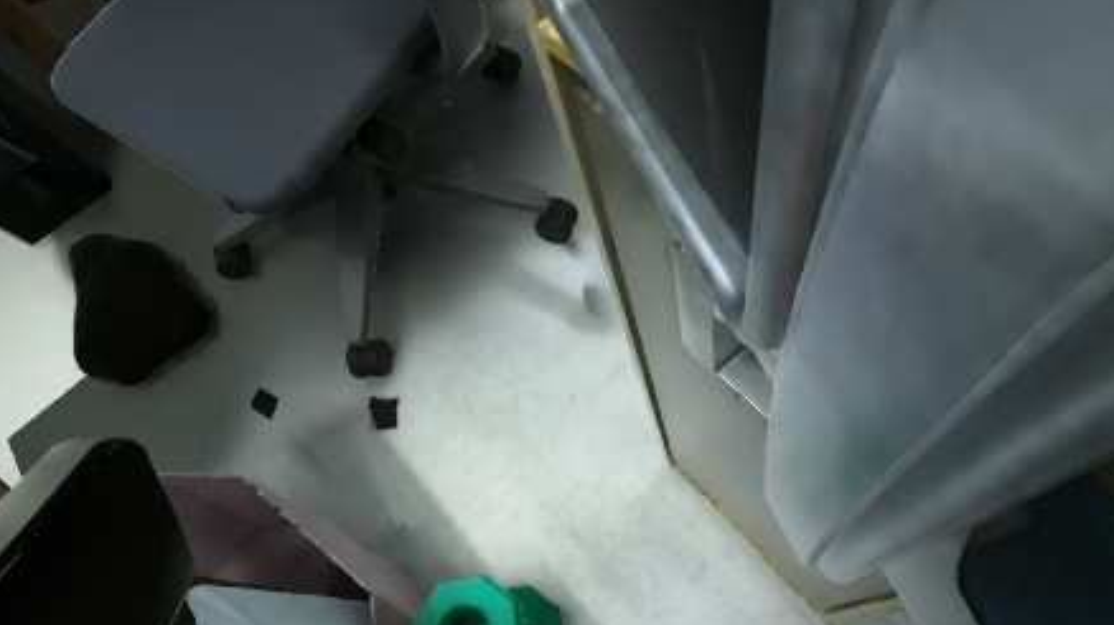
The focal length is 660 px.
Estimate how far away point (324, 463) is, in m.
1.072
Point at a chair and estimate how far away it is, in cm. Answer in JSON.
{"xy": [247, 67], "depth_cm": 78.4}
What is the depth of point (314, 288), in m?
1.201
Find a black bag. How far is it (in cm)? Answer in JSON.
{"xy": [113, 316], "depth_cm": 115.2}
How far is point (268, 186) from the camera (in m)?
0.722
